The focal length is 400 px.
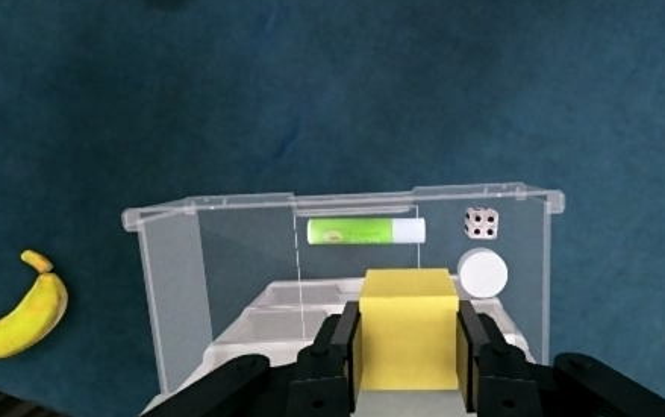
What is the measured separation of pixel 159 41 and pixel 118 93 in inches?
2.38

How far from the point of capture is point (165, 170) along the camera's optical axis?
404 millimetres

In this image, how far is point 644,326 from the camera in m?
0.344

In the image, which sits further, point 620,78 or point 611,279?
point 611,279

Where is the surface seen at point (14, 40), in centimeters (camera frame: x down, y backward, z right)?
(-15.0, -41.0, -27.4)

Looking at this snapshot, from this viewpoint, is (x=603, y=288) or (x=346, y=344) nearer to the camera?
(x=346, y=344)

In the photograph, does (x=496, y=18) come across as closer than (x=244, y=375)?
No

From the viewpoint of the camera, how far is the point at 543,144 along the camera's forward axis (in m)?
0.339

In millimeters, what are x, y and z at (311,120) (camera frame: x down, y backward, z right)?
(-80, -373, -14)

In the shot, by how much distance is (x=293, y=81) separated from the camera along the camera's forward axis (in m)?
0.371

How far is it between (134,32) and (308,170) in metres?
0.194

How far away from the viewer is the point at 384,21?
349 millimetres

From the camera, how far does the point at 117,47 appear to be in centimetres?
39.5

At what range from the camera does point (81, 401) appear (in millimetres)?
456

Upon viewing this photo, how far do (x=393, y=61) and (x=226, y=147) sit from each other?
6.75 inches

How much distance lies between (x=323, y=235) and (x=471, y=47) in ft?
0.752

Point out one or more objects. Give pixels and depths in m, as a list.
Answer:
- green tube [353, 234]: 0.230 m
- yellow cube [406, 340]: 0.136 m

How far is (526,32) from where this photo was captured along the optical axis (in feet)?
1.078
